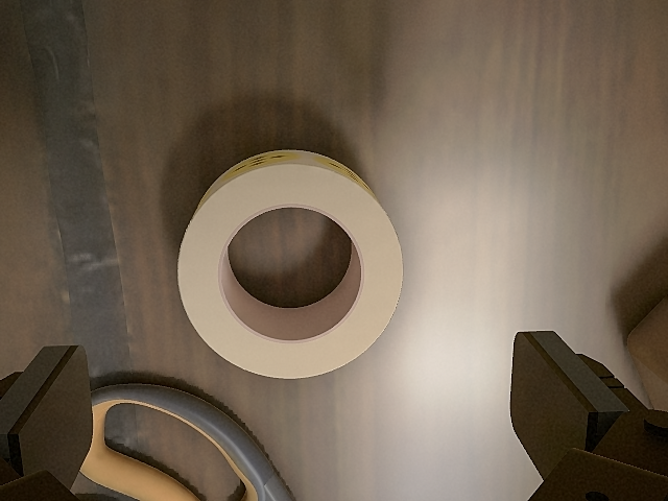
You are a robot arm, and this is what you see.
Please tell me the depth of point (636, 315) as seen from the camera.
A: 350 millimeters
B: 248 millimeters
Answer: B
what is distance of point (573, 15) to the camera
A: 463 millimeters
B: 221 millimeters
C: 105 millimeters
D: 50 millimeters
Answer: B
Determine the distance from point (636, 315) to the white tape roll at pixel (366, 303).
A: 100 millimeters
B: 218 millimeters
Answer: A
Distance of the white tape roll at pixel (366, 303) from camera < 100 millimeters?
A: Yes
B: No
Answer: B
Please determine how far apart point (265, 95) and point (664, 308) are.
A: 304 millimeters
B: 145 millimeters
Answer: B
